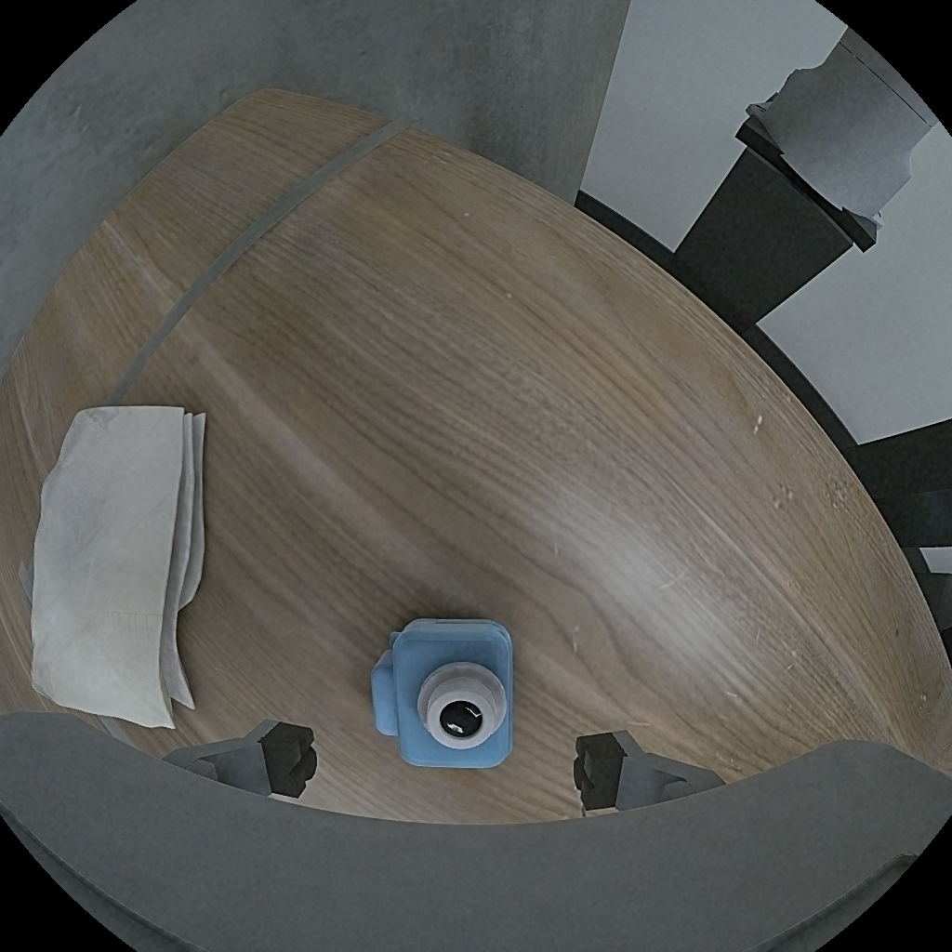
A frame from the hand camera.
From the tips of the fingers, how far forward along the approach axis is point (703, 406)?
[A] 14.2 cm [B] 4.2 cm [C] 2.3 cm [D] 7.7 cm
D
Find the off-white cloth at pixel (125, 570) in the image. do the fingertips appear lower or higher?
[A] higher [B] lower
B
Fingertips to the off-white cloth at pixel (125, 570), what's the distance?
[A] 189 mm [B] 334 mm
A
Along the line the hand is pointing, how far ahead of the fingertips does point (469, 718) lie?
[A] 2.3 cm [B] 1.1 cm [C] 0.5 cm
A
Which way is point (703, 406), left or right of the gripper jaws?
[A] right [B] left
A
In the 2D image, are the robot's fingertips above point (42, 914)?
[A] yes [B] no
A
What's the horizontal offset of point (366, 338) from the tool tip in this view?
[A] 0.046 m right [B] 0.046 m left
B
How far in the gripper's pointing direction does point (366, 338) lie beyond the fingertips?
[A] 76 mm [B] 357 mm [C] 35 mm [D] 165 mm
A
